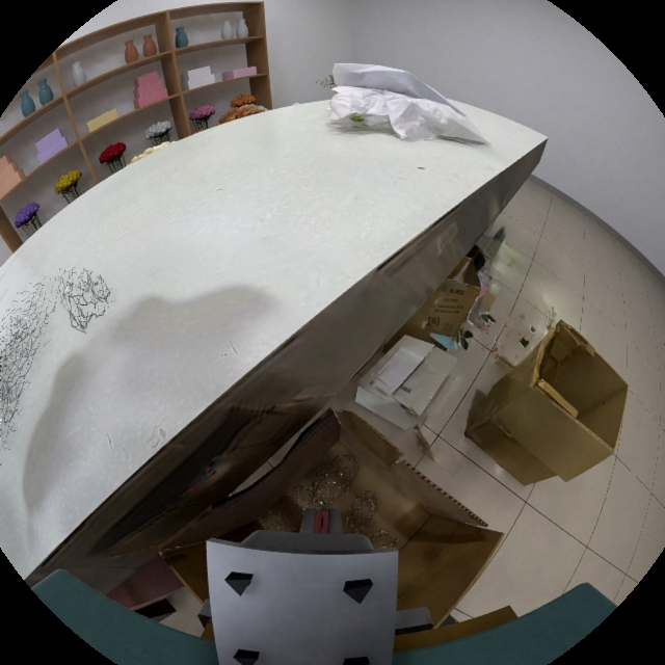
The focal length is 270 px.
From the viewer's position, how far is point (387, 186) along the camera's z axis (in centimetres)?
28.6

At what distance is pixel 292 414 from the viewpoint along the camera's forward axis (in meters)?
0.257

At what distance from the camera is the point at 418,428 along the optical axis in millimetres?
965

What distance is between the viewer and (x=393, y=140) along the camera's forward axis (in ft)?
1.346

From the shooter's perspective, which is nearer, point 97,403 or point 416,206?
point 97,403

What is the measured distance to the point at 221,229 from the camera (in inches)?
9.39

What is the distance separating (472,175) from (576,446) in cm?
74.3

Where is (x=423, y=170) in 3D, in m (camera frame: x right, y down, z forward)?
(0.128, -0.228, 0.324)

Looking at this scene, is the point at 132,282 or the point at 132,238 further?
the point at 132,238

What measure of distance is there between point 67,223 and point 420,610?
0.655 meters

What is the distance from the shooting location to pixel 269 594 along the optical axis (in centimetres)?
2.5

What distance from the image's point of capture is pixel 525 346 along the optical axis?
1159mm

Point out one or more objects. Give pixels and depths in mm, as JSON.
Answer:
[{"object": "white box", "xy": [417, 363], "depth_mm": 894}]

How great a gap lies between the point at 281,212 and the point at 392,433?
0.908m

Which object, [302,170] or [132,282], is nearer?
[132,282]

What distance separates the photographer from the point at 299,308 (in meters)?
0.180

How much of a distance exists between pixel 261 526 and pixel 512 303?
157.4 cm

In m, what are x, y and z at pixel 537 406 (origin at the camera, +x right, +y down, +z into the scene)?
(0.554, 0.200, 0.573)
